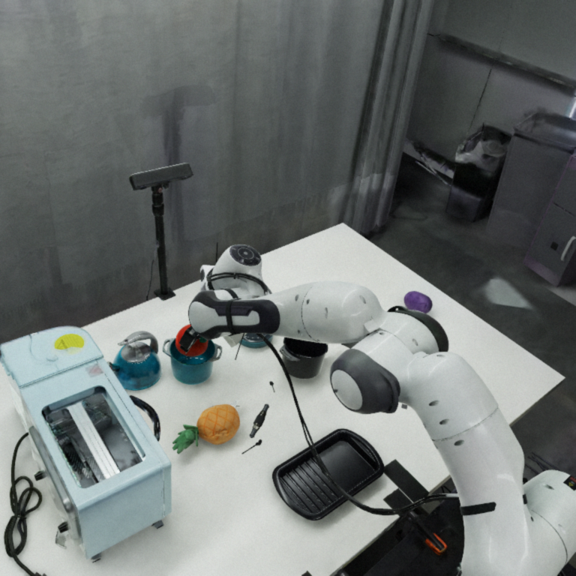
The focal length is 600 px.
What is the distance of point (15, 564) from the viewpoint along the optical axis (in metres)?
1.14

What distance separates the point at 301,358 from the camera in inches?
59.75

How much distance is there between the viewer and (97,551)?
1.14 metres

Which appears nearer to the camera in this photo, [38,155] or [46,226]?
[38,155]

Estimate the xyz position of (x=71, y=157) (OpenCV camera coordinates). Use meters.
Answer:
(-0.663, -0.401, 1.835)

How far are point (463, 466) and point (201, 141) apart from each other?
1.70m

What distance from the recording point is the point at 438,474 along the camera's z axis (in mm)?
1401

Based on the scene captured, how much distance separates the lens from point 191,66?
2045 millimetres

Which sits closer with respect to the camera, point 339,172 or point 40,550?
point 40,550

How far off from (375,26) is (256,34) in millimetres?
673

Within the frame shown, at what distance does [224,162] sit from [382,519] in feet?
5.06

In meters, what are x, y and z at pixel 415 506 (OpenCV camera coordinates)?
(0.210, 0.360, 0.988)

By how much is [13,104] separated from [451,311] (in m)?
1.41

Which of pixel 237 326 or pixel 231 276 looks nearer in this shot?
pixel 237 326

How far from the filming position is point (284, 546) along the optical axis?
122.7cm

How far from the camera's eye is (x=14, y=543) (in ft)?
3.85

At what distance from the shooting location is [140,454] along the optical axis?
3.761ft
